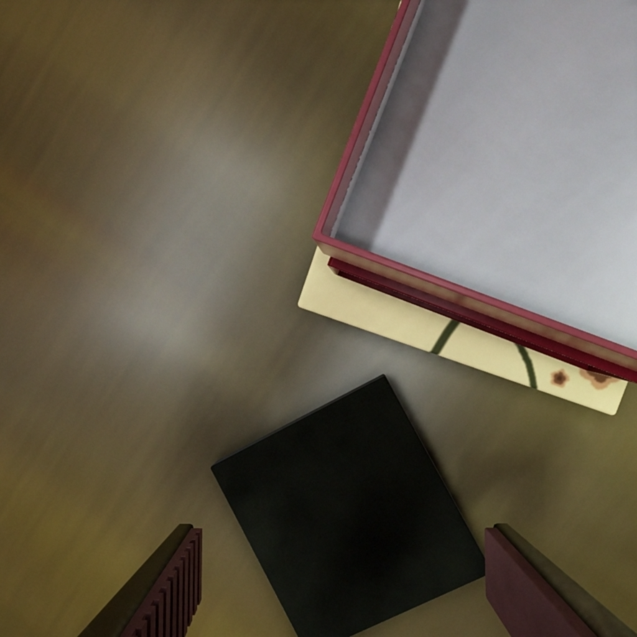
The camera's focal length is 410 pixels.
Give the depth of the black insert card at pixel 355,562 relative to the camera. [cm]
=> 15.2 cm.
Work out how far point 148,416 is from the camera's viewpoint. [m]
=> 0.170 m.
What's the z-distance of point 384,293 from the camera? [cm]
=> 12.7 cm.
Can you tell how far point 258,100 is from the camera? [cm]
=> 16.3 cm.
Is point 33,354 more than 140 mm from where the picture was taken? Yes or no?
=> Yes.
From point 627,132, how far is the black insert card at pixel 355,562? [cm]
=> 15.7 cm.
